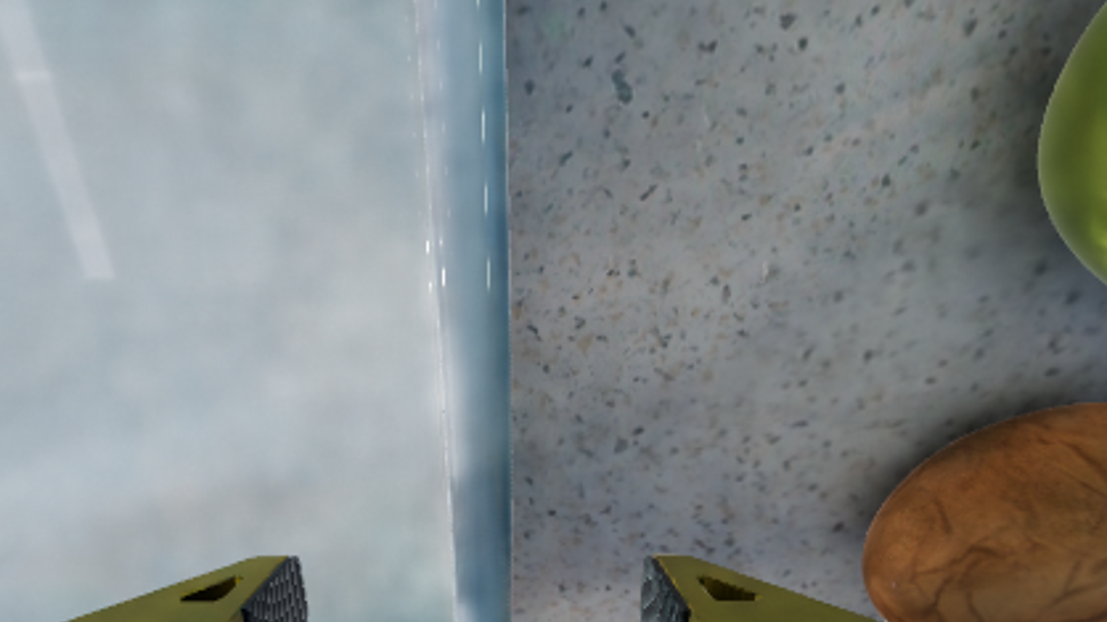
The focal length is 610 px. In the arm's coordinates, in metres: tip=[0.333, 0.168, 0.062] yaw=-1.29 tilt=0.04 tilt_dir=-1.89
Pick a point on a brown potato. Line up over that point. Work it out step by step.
Brown potato: pixel (997, 557)
Going straight down, the gripper lands at: (473, 332)
Error right in the picture ≈ 0.131 m
Error up in the picture ≈ -0.049 m
Picture right, in the arm's axes = (cos(yaw), sin(yaw)) = (cos(-1.29), sin(-1.29)) = (0.277, -0.961)
Picture up, in the arm's axes = (-sin(yaw), cos(yaw)) = (0.961, 0.277)
Move = error right × picture right + error up × picture up = 0.131 × (0.277, -0.961) + (-0.049) × (0.961, 0.277) = (-0.011, -0.139) m
New position = tip + move = (0.333, 0.168) + (-0.011, -0.139) = (0.322, 0.029) m
Distance to move = √((-0.011)² + (-0.139)²) = 0.139 m
Already lined up (within 0.02 m)? 0.139 ≥ 0.02, so no
